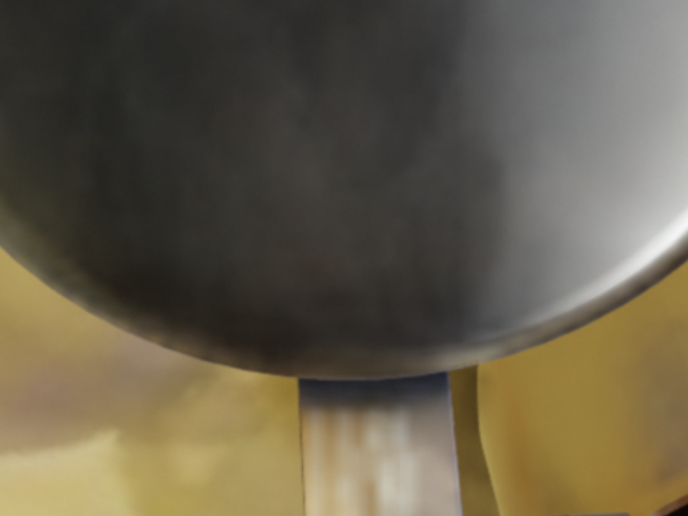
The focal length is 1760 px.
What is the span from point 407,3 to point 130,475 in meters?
0.17

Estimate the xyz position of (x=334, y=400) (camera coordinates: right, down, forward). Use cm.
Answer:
(-0.1, 1.4, 17.4)

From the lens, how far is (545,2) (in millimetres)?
149

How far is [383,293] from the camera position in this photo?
16.4 centimetres

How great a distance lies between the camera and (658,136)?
0.16 metres

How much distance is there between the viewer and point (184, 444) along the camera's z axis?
301 millimetres

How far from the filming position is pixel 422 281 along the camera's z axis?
0.16 m

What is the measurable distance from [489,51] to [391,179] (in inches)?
0.58

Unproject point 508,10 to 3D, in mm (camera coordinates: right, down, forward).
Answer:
(14, -21, 149)

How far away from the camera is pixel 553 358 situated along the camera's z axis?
25.9cm

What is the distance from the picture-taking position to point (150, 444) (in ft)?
0.99

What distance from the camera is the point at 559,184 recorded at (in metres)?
0.16

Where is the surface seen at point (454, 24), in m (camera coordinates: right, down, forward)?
(0.009, -0.020, 0.150)

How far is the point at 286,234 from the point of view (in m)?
0.16
